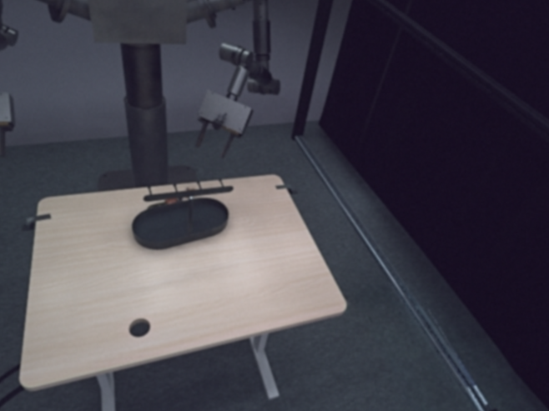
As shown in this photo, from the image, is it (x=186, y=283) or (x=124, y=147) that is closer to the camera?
(x=186, y=283)

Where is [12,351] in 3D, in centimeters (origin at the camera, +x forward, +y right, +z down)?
(160.3, -106.9, 59.7)

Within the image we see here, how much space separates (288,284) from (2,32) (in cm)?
130.3

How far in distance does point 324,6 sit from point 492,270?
176.9cm

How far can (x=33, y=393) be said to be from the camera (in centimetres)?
150.1

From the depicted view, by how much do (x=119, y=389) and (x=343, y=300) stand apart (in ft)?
3.384

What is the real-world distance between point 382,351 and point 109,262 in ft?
4.363

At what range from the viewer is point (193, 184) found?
137.2cm

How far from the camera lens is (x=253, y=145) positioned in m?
2.904

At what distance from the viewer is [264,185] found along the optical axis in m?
1.427

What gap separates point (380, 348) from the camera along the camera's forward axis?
6.049 ft

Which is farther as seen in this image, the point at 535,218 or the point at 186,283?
the point at 535,218

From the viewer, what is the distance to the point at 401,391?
1706 millimetres

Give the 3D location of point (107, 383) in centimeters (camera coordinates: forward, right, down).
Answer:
(145.1, -61.9, 65.8)

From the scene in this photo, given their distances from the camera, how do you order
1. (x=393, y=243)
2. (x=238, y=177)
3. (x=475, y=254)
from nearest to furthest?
(x=475, y=254) → (x=393, y=243) → (x=238, y=177)

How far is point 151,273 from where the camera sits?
1083 millimetres

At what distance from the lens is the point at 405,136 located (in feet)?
6.939
